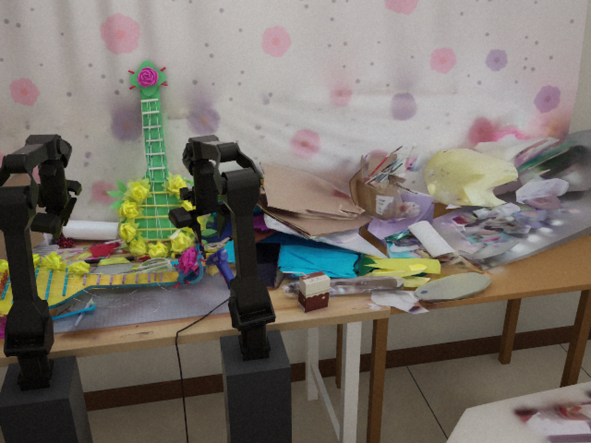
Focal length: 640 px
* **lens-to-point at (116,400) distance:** 230 cm
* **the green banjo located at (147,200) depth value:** 181 cm
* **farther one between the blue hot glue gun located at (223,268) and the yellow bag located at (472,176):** the yellow bag
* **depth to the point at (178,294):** 163 cm
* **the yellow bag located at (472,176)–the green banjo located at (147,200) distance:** 98 cm
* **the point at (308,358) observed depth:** 226 cm
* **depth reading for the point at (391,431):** 220 cm
